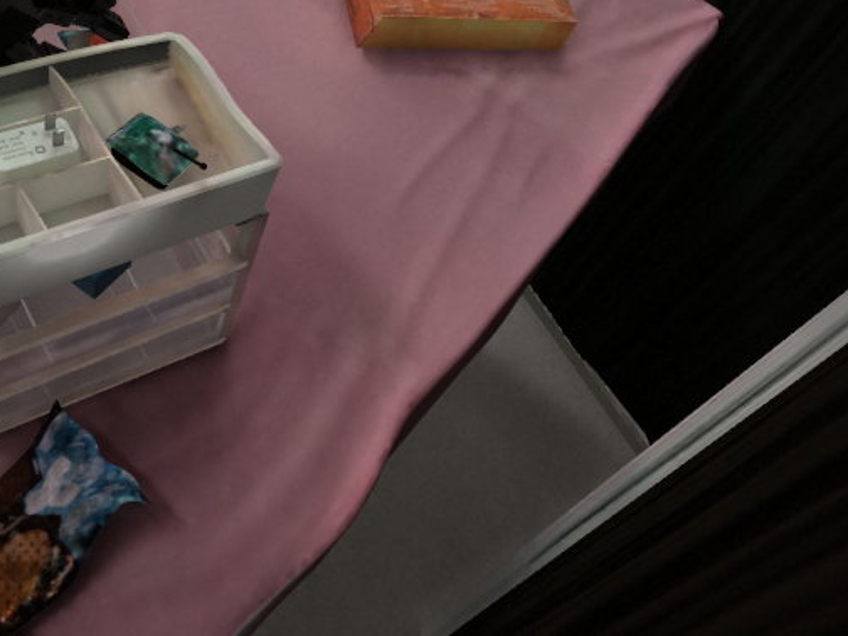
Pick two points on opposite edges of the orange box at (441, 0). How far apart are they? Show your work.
Physical span ≈ 23.8 cm
Opposite edges: (345, 0), (568, 2)
Apparent span = √((568 − 345)² + (2 − 0)²) = 223 px
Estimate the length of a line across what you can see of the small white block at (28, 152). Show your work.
Physical span ≈ 3.0 cm
Opposite edges: (21, 127), (35, 176)
Apparent span = √((35 − 21)² + (176 − 127)²) = 51 px
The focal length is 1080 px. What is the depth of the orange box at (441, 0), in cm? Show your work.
Distance from the camera = focal length × physical span ÷ apparent span = 1080 × 23.8 ÷ 223 = 115.3 cm
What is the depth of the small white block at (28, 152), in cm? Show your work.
Distance from the camera = focal length × physical span ÷ apparent span = 1080 × 3.0 ÷ 51 = 63.5 cm
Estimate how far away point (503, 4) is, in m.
1.11
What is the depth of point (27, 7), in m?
0.61
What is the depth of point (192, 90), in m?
0.74
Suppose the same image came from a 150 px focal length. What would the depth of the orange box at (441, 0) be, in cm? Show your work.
Distance from the camera = focal length × physical span ÷ apparent span = 150 × 23.8 ÷ 223 = 16.0 cm
